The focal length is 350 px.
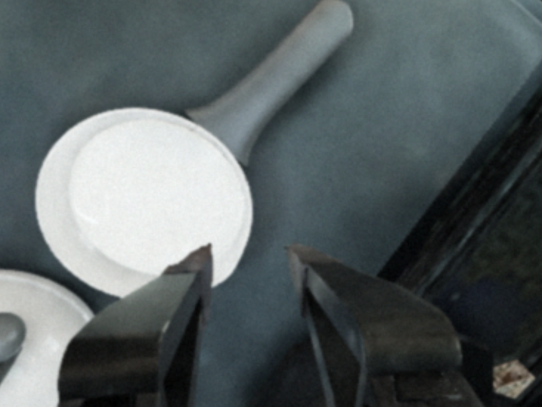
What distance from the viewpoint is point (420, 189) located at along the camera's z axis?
24.4 cm

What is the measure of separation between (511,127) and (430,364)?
22.2cm

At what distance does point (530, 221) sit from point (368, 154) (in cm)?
14.7

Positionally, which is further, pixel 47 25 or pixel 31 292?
pixel 31 292

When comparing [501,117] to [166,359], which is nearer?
[166,359]

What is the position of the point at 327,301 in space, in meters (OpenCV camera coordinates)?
(0.015, 0.027, 0.099)

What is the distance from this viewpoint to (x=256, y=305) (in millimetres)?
266

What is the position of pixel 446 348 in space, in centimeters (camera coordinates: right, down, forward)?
(3.5, 2.9, 7.3)

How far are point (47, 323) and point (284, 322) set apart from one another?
16.2 cm

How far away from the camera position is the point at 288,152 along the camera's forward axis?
21.7 centimetres

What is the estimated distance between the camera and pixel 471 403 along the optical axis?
6.8 cm

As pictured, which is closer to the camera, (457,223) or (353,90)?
(353,90)

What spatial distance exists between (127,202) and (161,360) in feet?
0.492

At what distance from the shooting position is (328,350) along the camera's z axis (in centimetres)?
11.1

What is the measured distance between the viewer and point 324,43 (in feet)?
0.537

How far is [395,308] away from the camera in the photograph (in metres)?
0.080

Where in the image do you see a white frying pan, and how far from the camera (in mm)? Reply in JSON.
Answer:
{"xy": [268, 86], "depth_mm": 168}

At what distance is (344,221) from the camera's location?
0.246 metres
